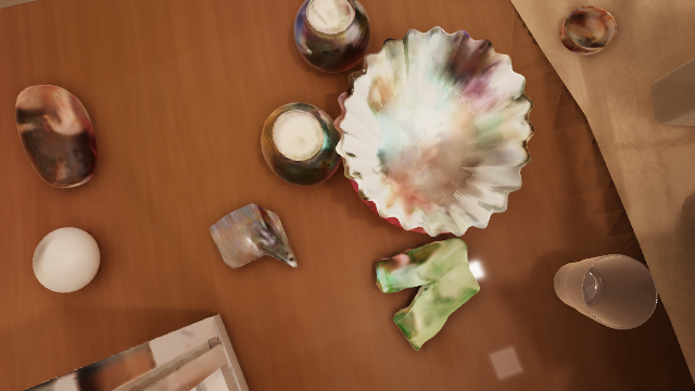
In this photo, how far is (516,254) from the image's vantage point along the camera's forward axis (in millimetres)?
352

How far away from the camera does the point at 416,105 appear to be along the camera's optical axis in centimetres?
35.2

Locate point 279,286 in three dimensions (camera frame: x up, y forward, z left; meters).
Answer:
(-0.082, 0.359, 0.061)

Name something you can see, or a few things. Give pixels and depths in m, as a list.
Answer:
- candle holder (313, 49): 0.341 m
- white fluted container (438, 106): 0.351 m
- small brown ring (595, 33): 0.369 m
- small dark round pot (307, 174): 0.326 m
- computer mouse (60, 127): 0.360 m
- white rounded ball (57, 265): 0.328 m

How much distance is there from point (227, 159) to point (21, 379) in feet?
0.887

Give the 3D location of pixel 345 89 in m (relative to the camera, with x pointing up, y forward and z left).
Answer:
(0.101, 0.382, 0.002)

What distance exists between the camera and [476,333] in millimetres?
344

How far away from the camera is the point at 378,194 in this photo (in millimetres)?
296

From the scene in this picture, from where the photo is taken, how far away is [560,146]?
1.192ft

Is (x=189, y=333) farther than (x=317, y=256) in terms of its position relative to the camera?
No

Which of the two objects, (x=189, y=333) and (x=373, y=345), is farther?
(x=373, y=345)

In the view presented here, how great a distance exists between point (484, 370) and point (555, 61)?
0.285 metres

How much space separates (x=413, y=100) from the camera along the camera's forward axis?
1.148 ft

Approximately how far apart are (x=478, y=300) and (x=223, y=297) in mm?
227

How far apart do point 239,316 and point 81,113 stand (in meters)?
0.244

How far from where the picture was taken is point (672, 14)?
1.200ft

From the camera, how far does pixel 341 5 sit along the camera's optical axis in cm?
33.5

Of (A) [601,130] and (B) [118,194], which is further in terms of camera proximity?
(B) [118,194]
